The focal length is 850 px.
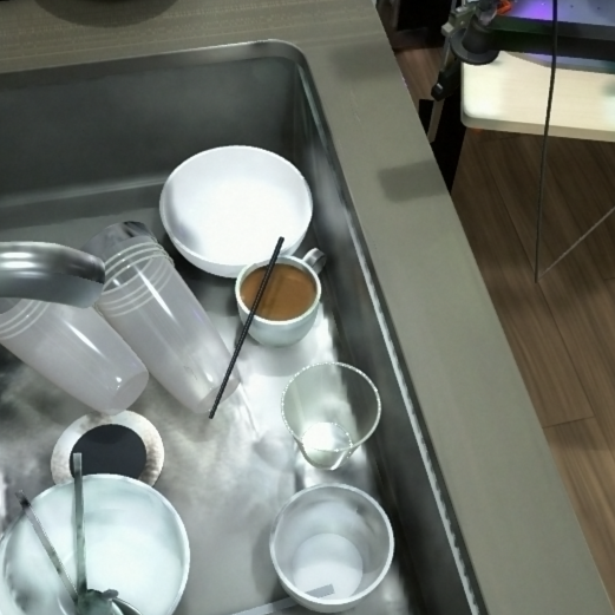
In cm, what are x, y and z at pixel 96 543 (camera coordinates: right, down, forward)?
(-20.0, 22.4, 80.9)

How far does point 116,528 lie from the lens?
812 millimetres

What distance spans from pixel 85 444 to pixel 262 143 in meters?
0.42

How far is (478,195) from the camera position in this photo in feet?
6.66

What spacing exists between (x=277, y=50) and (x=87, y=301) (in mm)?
466

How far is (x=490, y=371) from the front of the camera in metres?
0.71

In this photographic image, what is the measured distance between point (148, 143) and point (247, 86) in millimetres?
135

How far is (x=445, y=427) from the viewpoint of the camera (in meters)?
0.68

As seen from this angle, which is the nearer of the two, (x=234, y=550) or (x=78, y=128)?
(x=234, y=550)

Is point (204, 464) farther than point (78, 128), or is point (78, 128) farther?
point (78, 128)

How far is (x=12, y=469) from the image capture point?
0.85 m

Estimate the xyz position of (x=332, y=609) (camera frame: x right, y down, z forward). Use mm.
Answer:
(21, 262, 722)

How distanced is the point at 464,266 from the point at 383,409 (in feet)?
0.52

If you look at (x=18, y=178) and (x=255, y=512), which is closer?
(x=255, y=512)

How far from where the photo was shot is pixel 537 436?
68.1 centimetres

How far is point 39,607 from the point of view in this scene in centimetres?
76.6

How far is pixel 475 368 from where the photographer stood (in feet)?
2.34
